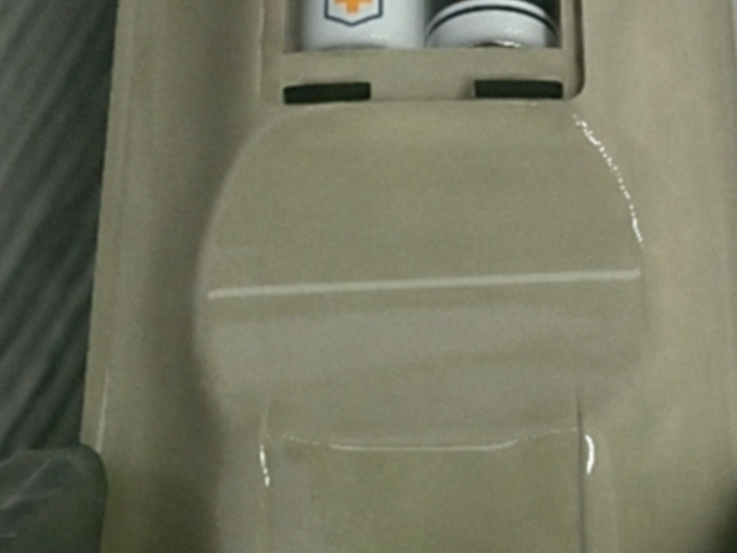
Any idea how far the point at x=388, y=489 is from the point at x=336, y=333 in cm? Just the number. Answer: 1.4
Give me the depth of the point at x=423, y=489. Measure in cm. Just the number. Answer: 13.3
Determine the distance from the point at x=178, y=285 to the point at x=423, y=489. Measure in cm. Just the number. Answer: 2.6
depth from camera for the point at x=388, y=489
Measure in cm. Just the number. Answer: 13.3
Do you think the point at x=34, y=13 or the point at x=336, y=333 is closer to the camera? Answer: point at x=336, y=333
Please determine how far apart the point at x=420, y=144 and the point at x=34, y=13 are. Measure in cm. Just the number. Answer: 6.7
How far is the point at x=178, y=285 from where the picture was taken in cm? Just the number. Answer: 14.7
